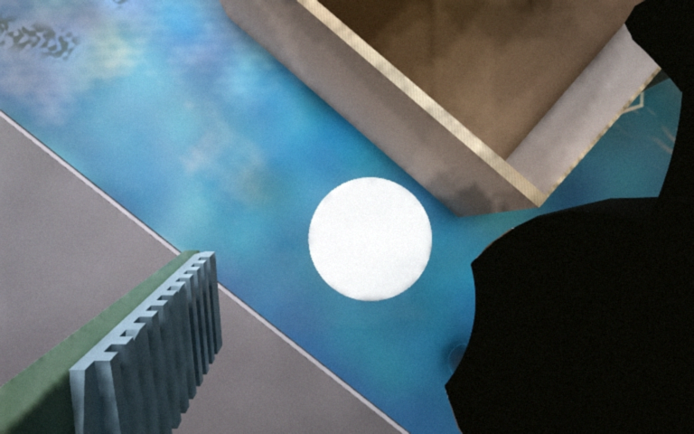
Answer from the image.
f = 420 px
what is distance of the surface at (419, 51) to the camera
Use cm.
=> Maybe 27.8cm.
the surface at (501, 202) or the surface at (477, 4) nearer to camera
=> The surface at (501, 202) is closest.
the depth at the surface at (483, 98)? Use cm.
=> The camera is 27.7cm from the surface at (483, 98).
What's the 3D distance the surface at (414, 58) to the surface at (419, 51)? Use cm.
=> Estimated: 0.6cm.
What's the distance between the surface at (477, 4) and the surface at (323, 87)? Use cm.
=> They're about 12.4cm apart.
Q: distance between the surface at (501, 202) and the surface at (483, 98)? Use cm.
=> roughly 11.3cm
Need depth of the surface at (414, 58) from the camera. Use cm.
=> Close to 27.8cm.
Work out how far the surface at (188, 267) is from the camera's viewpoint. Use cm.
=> Looks like 8.6cm.
